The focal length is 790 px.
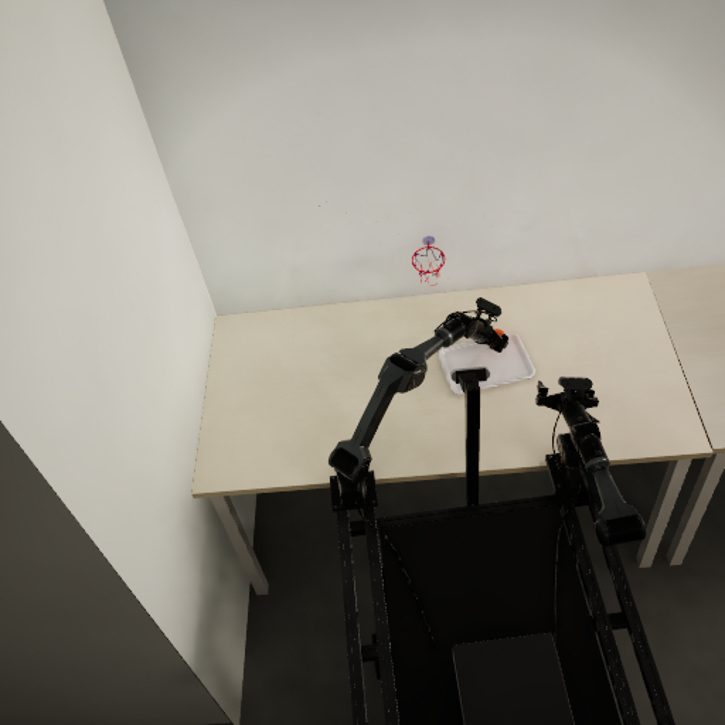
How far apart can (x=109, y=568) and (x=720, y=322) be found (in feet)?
6.182

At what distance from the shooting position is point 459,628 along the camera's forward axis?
191.5 cm

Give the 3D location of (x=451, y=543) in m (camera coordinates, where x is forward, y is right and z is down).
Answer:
(2.062, 0.230, 0.470)

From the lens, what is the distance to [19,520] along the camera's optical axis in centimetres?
148.3

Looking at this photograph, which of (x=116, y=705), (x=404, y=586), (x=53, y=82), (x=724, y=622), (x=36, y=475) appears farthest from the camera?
(x=724, y=622)

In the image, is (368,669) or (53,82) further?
(368,669)

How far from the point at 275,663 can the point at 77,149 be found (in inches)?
70.47

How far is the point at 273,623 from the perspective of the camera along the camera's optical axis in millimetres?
2738

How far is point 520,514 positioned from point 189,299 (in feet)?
3.742

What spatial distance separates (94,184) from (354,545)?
1680mm

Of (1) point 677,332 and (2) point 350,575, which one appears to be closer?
(2) point 350,575

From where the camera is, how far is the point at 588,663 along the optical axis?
6.006ft

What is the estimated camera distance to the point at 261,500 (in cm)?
306.3

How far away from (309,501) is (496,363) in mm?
1023

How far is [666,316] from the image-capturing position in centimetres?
246.8

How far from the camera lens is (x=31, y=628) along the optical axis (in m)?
1.861

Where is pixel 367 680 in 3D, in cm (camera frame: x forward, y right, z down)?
(258.2, 1.6, 103.6)

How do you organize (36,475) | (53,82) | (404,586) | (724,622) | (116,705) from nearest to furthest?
1. (36,475)
2. (53,82)
3. (404,586)
4. (116,705)
5. (724,622)

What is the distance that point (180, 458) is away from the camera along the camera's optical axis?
215.5 cm

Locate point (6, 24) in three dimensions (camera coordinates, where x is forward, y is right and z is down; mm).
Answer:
(1375, -618, -586)

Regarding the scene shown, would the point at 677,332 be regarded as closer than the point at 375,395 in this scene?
No

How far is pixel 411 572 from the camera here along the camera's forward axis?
2020 millimetres

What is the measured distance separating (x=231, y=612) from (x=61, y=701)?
550mm
